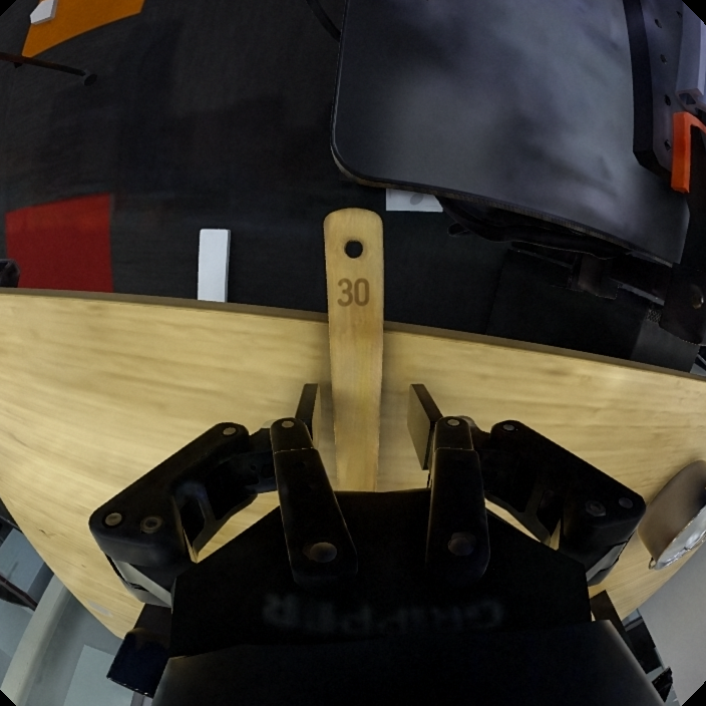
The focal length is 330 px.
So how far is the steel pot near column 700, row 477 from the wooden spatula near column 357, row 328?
36.5 cm

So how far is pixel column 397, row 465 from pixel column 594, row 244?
17.3 cm

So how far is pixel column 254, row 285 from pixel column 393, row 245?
37.4 cm

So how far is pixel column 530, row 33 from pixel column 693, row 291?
13.3 cm

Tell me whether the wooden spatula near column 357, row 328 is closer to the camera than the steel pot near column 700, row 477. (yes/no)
Yes

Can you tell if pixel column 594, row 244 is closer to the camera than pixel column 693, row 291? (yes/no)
No

